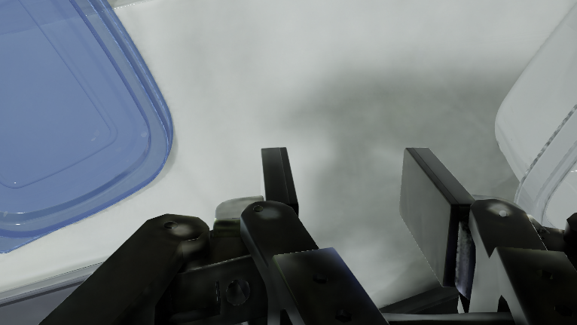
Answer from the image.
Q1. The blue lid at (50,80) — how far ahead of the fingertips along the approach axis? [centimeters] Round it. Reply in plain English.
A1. Along the tool axis, the blue lid at (50,80) sits beyond the tool tip by 9 centimeters.

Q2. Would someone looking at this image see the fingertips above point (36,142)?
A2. No.

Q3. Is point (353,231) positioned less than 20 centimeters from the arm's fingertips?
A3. yes

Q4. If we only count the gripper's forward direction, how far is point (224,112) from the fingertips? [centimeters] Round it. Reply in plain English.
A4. Ignoring sideways offset, point (224,112) is ahead of the fingertips along the tool axis by 10 centimeters.

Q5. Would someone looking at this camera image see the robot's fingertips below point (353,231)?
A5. No.

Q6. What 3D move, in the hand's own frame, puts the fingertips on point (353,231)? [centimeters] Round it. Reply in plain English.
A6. Using the gripper's own axes, the move from the fingertips to point (353,231) is 3 centimeters right, 8 centimeters down and 12 centimeters forward.

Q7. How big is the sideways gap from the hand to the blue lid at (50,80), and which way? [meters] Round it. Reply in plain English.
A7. The left-right offset of the blue lid at (50,80) with respect to the end effector is 0.11 meters left.

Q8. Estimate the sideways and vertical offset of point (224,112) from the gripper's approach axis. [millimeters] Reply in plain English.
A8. The sideways and vertical offset from the gripper's axis to point (224,112) is 34 millimeters left and 10 millimeters down.

